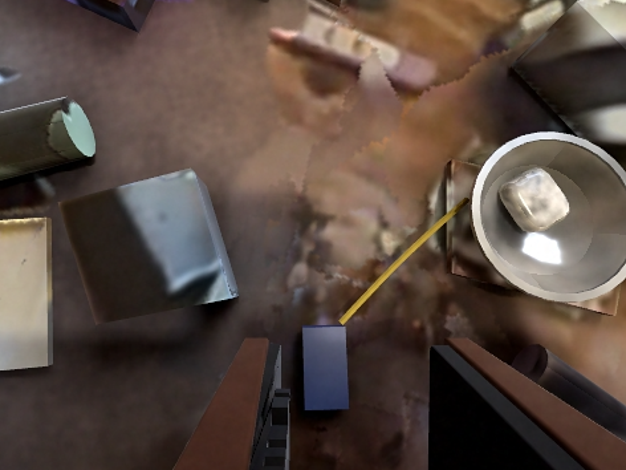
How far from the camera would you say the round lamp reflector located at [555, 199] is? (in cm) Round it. About 9 cm.
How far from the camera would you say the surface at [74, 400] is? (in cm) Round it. About 9 cm.
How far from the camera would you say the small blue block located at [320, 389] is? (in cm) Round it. About 9 cm.
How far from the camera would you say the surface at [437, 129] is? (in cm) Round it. About 10 cm.
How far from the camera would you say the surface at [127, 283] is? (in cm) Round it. About 7 cm.
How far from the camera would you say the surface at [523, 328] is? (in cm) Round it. About 10 cm.
